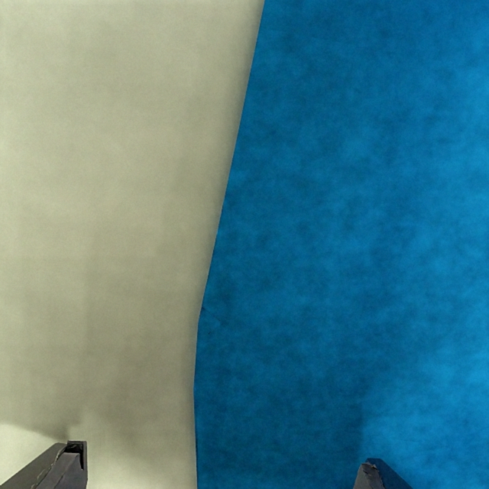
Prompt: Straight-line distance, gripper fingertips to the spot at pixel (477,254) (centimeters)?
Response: Approx. 5.7cm

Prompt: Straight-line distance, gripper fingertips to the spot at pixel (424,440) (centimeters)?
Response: Approx. 3.8cm

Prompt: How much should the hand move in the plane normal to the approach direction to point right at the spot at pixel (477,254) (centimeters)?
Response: 4.0cm to the right; 3.9cm up

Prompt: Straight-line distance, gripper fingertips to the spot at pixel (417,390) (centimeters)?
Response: Approx. 3.8cm

